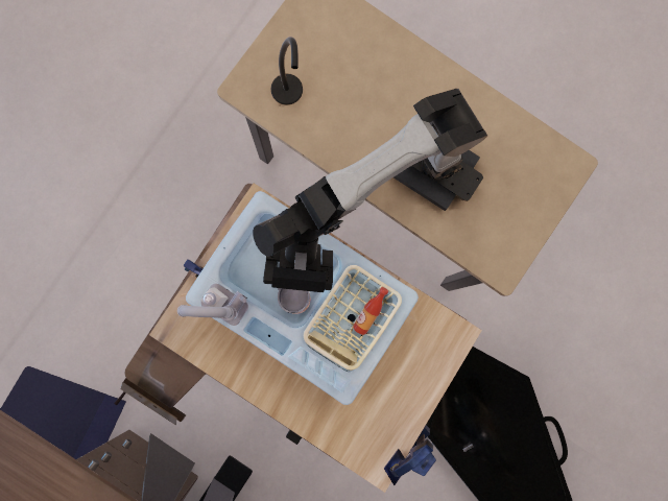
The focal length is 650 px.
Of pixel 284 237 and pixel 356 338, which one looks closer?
pixel 284 237

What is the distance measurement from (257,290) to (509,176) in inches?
24.29

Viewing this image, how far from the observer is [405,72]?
4.846ft

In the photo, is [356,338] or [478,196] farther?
[478,196]

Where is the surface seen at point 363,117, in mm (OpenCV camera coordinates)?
(67, -300, 1463)

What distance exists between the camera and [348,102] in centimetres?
146.5

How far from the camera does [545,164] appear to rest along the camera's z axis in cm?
146.2

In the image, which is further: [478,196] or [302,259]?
[478,196]

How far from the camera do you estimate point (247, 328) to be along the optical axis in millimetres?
1328

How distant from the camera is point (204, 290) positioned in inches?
51.11

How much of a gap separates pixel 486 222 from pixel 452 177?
5.15 inches

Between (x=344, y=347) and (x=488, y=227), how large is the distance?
42.4cm

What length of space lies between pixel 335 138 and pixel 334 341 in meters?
0.457

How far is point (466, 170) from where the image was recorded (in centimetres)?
141.4

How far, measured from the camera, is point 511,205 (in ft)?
4.756

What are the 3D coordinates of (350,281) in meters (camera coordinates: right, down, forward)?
(0.034, 0.065, 1.362)

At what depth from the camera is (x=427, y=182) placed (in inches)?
56.07
